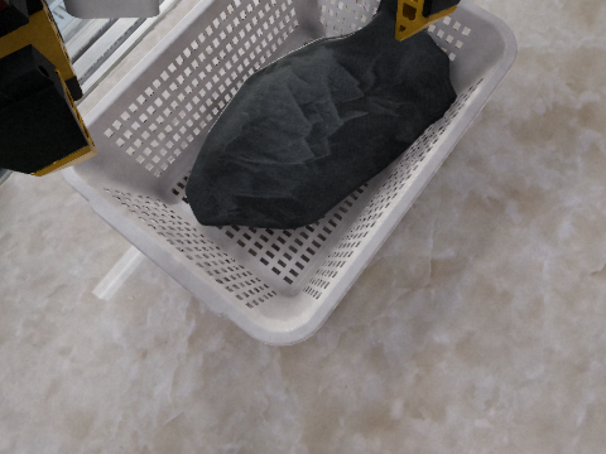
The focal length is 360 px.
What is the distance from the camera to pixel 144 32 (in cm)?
46.8

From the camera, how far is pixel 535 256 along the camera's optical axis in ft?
1.22

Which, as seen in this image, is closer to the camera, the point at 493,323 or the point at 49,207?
the point at 493,323

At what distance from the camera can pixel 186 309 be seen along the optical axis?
1.236 feet

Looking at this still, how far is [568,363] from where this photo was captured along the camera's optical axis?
34.4 cm

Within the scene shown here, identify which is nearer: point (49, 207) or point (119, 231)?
point (119, 231)

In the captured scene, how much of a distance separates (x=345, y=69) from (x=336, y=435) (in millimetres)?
353

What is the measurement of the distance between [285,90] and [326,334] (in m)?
0.25

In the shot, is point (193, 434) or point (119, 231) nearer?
point (119, 231)

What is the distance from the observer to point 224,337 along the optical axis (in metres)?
0.37

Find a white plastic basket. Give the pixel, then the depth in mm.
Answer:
(283,312), 307 mm

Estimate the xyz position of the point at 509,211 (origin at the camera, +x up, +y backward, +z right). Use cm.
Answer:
(1.7, -38.4, 22.3)

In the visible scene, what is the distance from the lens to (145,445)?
13.68 inches

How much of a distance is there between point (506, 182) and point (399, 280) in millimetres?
164

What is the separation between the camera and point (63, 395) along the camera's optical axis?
14.28 inches

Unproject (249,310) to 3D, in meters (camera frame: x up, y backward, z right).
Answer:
(-0.063, -0.275, -0.040)

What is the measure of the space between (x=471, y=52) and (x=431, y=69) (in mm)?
41

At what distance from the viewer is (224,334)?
0.37 m
